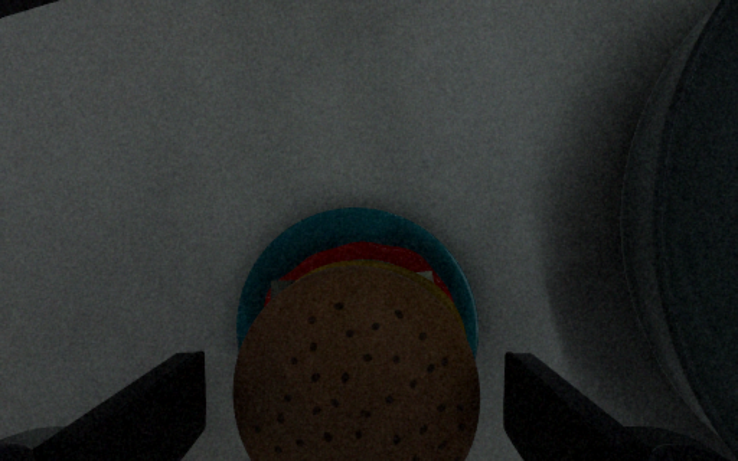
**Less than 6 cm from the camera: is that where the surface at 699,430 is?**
no

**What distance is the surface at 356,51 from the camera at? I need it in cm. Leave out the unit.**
13.7

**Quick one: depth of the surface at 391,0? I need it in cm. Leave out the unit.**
13.7

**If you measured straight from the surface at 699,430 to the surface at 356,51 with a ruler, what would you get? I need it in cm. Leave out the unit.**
22.7

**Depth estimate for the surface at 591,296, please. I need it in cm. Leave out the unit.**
13.9

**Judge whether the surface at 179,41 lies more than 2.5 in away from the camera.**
yes

